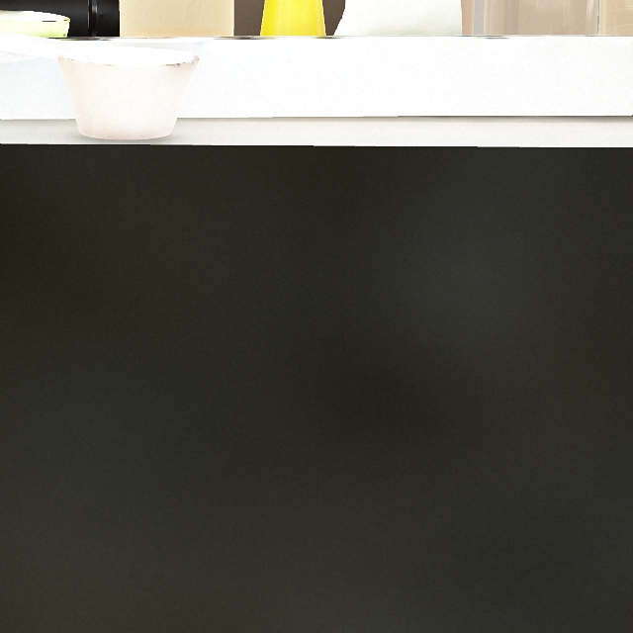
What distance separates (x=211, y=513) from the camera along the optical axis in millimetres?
1405

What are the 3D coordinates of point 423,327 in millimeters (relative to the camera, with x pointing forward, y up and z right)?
(1395, -6, 59)

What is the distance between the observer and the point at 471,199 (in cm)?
138.2

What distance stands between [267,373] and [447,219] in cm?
13.1

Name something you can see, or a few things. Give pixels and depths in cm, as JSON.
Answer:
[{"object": "small pinkish-white bowl", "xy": [134, 105], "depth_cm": 135.5}]

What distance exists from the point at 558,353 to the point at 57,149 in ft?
0.987

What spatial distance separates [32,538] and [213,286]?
174mm

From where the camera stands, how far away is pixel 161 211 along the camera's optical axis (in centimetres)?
136.4

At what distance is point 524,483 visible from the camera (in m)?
1.422

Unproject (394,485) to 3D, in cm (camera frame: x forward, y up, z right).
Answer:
(141.4, -9.5, 4.4)

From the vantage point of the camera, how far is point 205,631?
1.420 metres

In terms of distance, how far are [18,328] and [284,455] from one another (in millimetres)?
164

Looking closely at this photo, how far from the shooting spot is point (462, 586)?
4.697 ft

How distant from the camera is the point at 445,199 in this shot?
4.530 feet

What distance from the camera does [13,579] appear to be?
140.0cm
